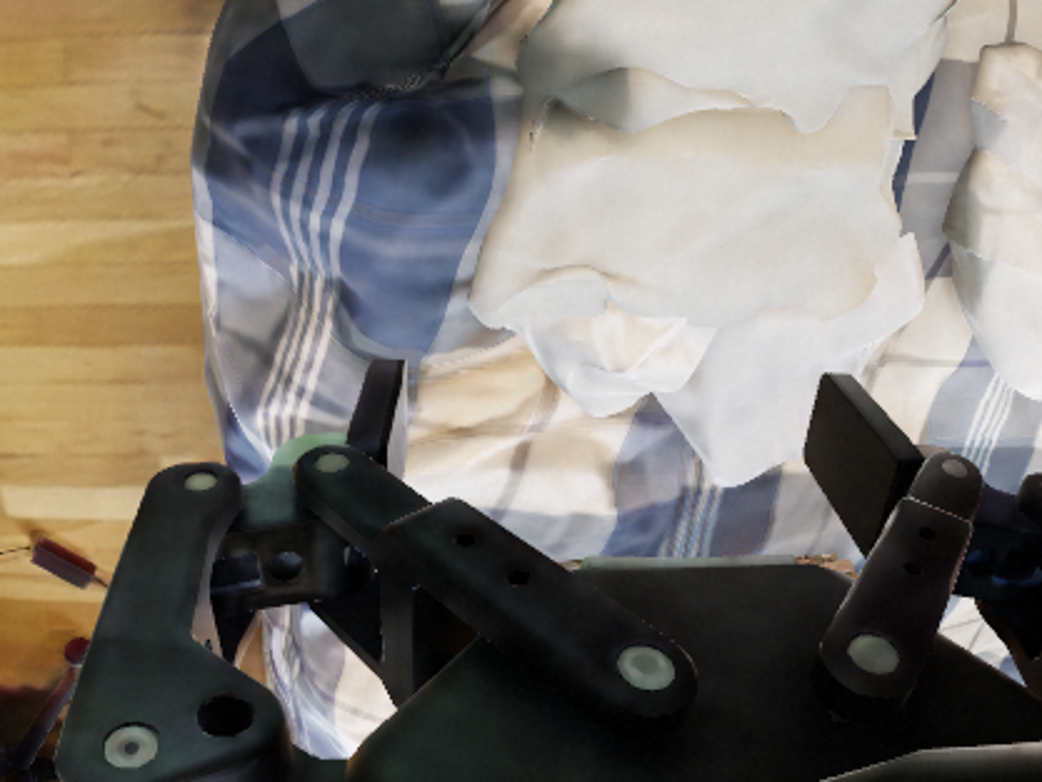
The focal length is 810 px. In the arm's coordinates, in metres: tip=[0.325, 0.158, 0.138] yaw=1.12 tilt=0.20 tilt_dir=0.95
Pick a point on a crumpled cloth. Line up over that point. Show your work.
Crumpled cloth: at (660, 48)
Going straight down, the gripper lands at: (452, 177)
Error right in the picture ≈ 0.084 m
Error up in the picture ≈ 0.059 m
Picture right, in the arm's axes = (cos(yaw), sin(yaw)) = (cos(1.12), sin(1.12)) = (0.436, 0.900)
Picture up, in the arm's axes = (-sin(yaw), cos(yaw)) = (-0.900, 0.436)
Move = error right × picture right + error up × picture up = 0.084 × (0.436, 0.900) + 0.059 × (-0.900, 0.436) = (-0.016, 0.101) m
Target = tip + move = (0.325, 0.158) + (-0.016, 0.101) = (0.309, 0.259) m
Length of the move = √((-0.016)² + 0.101²) = 0.102 m
Lined up before the move (within 0.02 m)? 0.102 ≥ 0.02, so no
